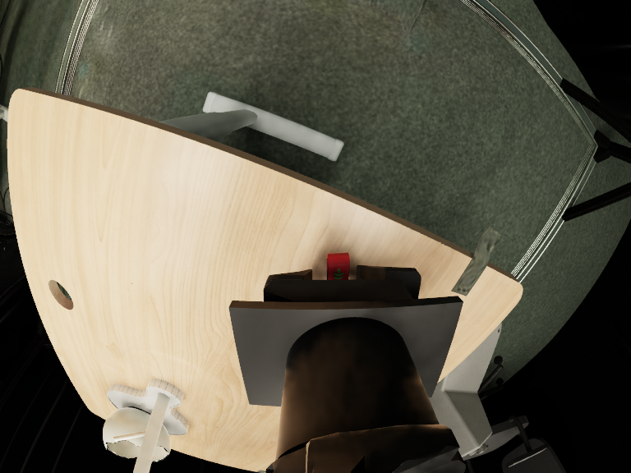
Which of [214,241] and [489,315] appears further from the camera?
[489,315]

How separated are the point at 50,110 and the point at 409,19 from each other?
0.867 meters

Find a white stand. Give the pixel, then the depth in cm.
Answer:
(162, 400), 29.5 cm

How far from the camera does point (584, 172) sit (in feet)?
2.407

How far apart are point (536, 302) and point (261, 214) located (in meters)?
1.611

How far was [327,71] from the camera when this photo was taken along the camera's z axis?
2.230ft

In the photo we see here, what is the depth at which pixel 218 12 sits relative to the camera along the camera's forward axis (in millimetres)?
578

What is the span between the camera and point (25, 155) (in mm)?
154

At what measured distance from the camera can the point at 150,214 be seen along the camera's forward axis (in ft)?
0.621

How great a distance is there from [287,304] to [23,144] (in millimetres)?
313

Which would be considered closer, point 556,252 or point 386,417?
point 386,417

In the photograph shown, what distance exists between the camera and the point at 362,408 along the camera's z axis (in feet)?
0.208

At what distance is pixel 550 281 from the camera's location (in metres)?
1.056

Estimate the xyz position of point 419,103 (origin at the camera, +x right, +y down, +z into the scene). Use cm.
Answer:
(31.5, -40.3, 71.7)

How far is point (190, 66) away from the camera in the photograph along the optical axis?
0.653m

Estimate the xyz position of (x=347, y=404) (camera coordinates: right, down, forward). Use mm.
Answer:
(9, 47, 66)

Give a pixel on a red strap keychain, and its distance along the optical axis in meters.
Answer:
(333, 268), 0.195 meters

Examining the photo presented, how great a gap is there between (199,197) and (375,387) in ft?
0.554

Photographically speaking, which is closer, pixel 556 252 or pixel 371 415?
pixel 371 415
